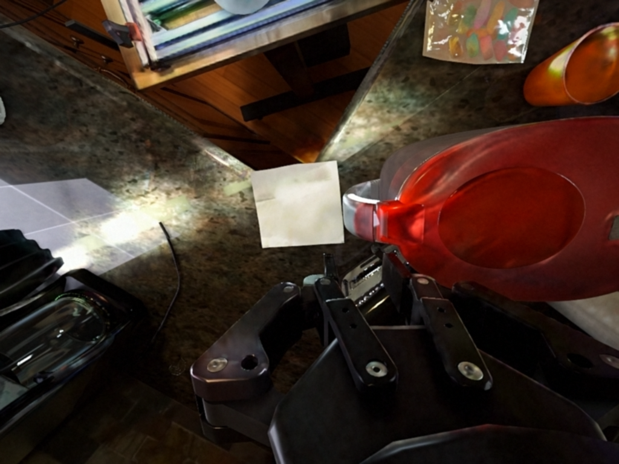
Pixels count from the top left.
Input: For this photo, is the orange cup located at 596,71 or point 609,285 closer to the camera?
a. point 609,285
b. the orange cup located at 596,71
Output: a.
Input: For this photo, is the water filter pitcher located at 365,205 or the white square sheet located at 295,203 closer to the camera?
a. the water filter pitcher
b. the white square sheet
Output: a.
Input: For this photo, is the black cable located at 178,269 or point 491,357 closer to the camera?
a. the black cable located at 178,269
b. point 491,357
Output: b.
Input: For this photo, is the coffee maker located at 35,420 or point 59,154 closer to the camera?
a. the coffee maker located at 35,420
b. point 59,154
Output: a.
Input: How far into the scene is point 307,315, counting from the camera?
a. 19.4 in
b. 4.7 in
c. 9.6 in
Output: b.
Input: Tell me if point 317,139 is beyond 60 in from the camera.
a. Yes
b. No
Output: b.
